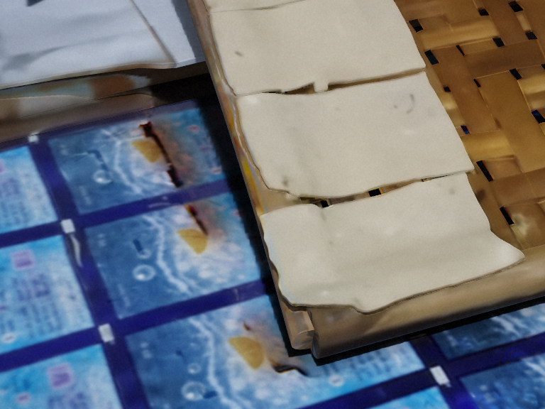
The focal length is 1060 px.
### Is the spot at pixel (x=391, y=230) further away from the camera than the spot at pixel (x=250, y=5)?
no

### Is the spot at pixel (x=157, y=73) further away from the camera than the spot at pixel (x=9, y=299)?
yes

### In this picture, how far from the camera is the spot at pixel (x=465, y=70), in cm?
56.3 centimeters

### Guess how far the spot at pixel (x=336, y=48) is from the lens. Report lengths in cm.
56.4 centimeters

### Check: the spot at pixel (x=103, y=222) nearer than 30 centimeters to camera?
no

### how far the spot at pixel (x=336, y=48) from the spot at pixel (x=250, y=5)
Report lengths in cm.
5.5 centimeters

